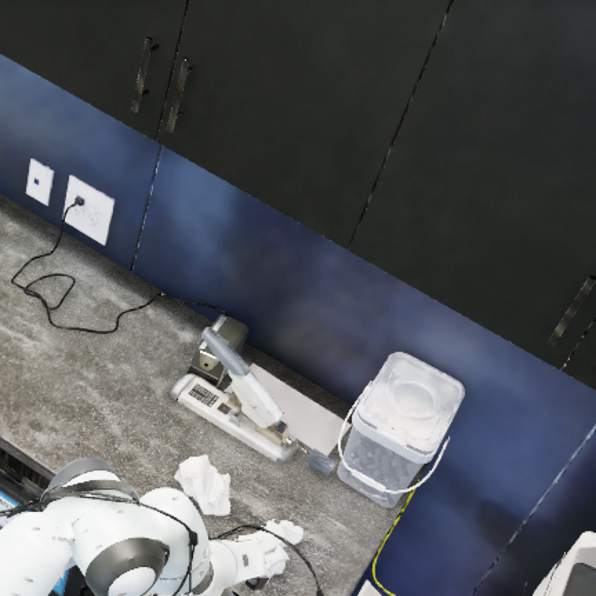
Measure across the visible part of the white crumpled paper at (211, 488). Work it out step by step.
Physical size ~ 13.8 cm
Endpoints: (186, 461), (230, 508)
Apparent size = sqrt((230 - 186)**2 + (508 - 461)**2) = 64 px
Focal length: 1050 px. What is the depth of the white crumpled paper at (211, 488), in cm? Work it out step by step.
Depth = focal length * physical size / apparent size = 1050 * 13.8 / 64 = 226.4 cm
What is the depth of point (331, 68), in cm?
174.7
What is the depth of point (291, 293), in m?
2.476
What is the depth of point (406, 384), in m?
2.305
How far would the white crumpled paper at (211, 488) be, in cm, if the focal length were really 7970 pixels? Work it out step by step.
Depth = focal length * physical size / apparent size = 7970 * 13.8 / 64 = 1718.5 cm
